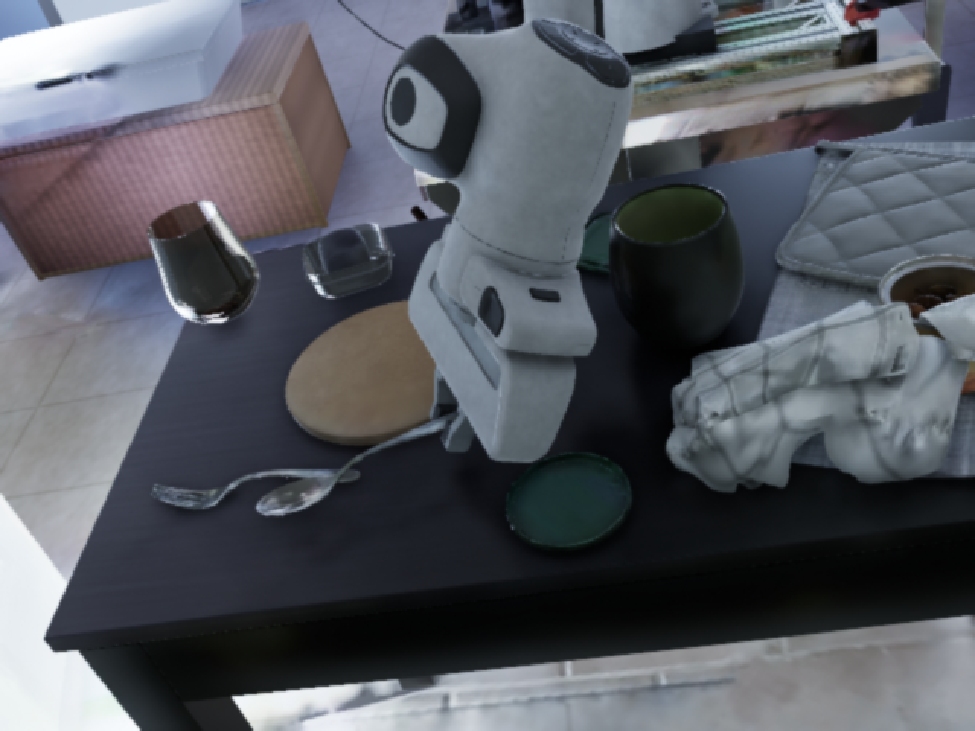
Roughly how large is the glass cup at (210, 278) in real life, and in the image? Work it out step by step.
Physical span ≈ 12.2 cm
Endpoints: (174, 207), (231, 319)
Apparent span = √((231 − 174)² + (319 − 207)²) = 126 px
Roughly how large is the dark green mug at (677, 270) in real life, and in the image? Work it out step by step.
Physical span ≈ 13.1 cm
Endpoints: (677, 182), (677, 348)
Apparent span = 348 − 182 = 166 px
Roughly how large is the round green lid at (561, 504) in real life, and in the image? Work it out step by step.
Physical span ≈ 8.8 cm
Endpoints: (508, 522), (629, 482)
Apparent span = √((629 − 508)² + (522 − 482)²) = 127 px
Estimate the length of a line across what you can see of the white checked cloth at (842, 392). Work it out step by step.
Physical span ≈ 18.7 cm
Endpoints: (671, 405), (962, 384)
Apparent span = √((962 − 671)² + (405 − 384)²) = 292 px
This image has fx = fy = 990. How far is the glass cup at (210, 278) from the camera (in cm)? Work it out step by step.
Depth = focal length × physical span ÷ apparent span = 990 × 12.2 ÷ 126 = 95.9 cm
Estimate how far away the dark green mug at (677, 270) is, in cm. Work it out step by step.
Depth = focal length × physical span ÷ apparent span = 990 × 13.1 ÷ 166 = 78.1 cm
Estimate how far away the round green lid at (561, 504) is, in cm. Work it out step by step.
Depth = focal length × physical span ÷ apparent span = 990 × 8.8 ÷ 127 = 68.6 cm
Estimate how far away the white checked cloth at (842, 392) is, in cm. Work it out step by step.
Depth = focal length × physical span ÷ apparent span = 990 × 18.7 ÷ 292 = 63.4 cm
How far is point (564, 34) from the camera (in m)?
0.59
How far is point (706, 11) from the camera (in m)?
1.17
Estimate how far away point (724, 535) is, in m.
0.64
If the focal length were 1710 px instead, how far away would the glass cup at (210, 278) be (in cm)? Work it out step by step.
Depth = focal length × physical span ÷ apparent span = 1710 × 12.2 ÷ 126 = 165.6 cm
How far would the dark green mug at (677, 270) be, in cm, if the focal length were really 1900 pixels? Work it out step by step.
Depth = focal length × physical span ÷ apparent span = 1900 × 13.1 ÷ 166 = 149.9 cm
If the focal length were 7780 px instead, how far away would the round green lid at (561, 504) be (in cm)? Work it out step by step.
Depth = focal length × physical span ÷ apparent span = 7780 × 8.8 ÷ 127 = 539.1 cm
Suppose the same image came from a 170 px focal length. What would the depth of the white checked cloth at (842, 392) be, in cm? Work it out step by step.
Depth = focal length × physical span ÷ apparent span = 170 × 18.7 ÷ 292 = 10.9 cm
